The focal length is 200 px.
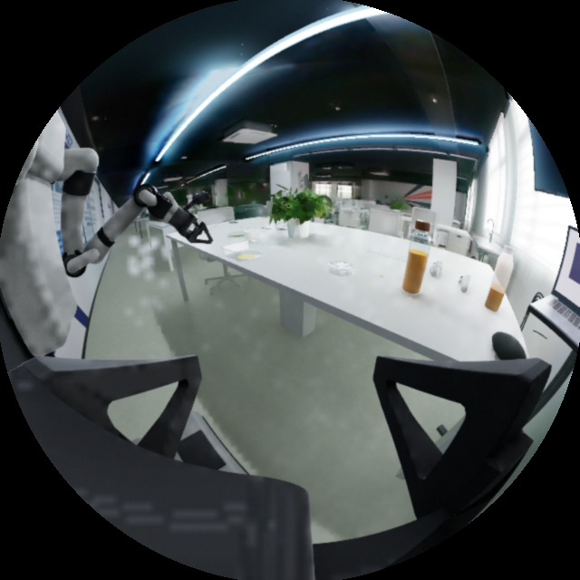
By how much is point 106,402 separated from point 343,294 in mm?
565

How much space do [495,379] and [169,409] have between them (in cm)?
11.0

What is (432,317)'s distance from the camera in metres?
0.435

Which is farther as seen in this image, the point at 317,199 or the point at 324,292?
the point at 317,199

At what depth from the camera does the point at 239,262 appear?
0.822m

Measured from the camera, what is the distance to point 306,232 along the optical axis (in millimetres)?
1236

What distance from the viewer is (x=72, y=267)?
304mm

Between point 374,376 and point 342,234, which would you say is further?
point 342,234

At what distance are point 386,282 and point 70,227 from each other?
953 mm

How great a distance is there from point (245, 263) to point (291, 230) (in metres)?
0.525

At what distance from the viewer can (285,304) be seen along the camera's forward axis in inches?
60.92

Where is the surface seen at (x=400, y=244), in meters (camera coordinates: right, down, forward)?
(0.723, -0.300, 1.175)

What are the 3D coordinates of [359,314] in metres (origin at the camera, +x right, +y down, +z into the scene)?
(0.167, 0.058, 0.468)

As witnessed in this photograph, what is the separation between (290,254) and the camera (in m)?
0.914

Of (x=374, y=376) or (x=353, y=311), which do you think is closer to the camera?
(x=374, y=376)

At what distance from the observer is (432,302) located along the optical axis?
0.505 meters

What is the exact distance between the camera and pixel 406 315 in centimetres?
45.1
